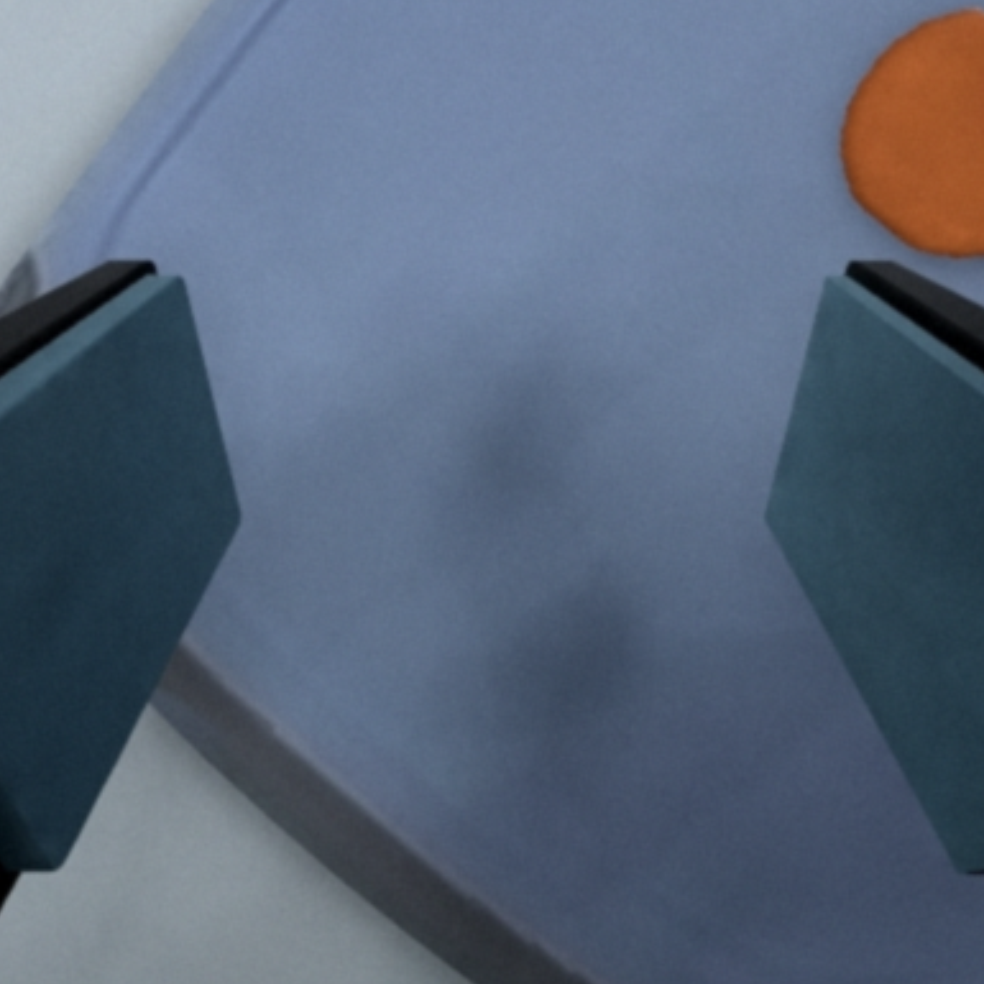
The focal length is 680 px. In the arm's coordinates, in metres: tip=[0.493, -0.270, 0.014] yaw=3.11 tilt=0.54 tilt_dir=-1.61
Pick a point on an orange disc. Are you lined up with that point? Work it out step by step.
Orange disc: at (957, 90)
Going straight down, the gripper lands at: (498, 419)
Error right in the picture ≈ 0.080 m
Error up in the picture ≈ 0.058 m
Picture right, in the arm's axes = (cos(yaw), sin(yaw)) = (cos(3.11), sin(3.11)) = (-1.000, 0.032)
Picture up, in the arm's axes = (-sin(yaw), cos(yaw)) = (-0.032, -1.000)
Move = error right × picture right + error up × picture up = 0.080 × (-1.000, 0.032) + 0.058 × (-0.032, -1.000) = (-0.082, -0.055) m
Goal = tip + move = (0.493, -0.270) + (-0.082, -0.055) = (0.411, -0.325) m
Distance to move = √((-0.082)² + (-0.055)²) = 0.099 m
Lined up (within 0.02 m)? 0.099 ≥ 0.02, so no
